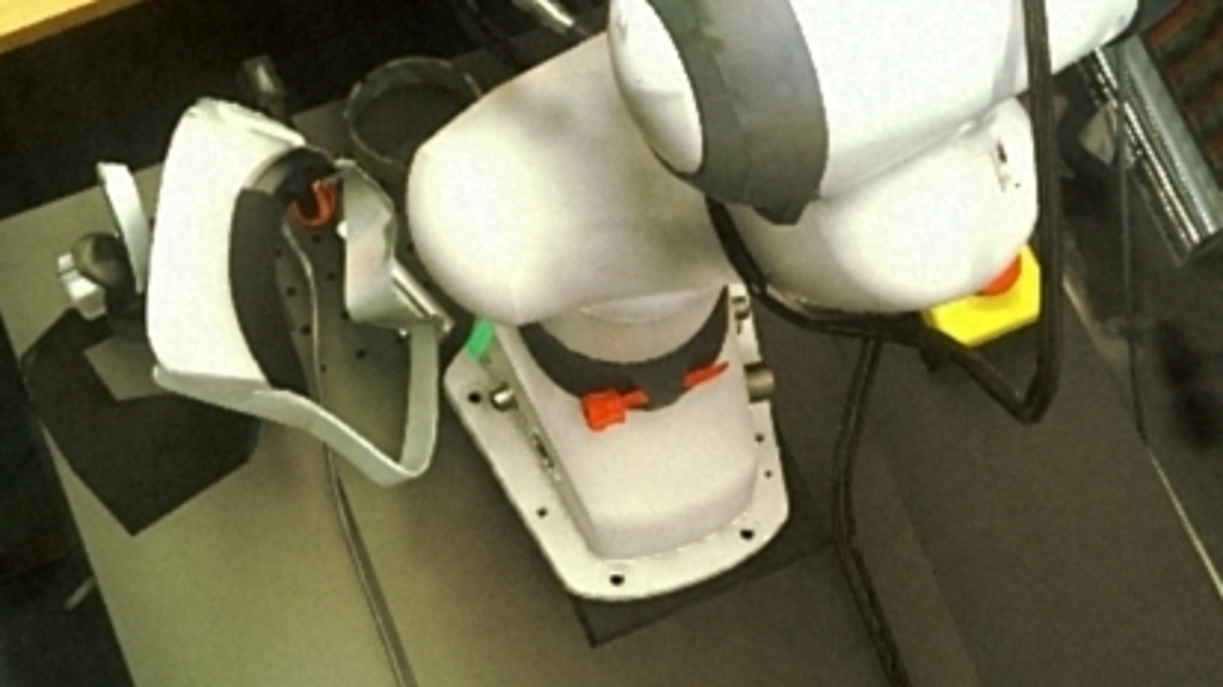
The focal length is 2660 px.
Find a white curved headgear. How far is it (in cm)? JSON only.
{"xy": [199, 235], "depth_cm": 138.0}
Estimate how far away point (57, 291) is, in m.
1.601
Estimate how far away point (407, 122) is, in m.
1.646
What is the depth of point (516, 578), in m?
1.551
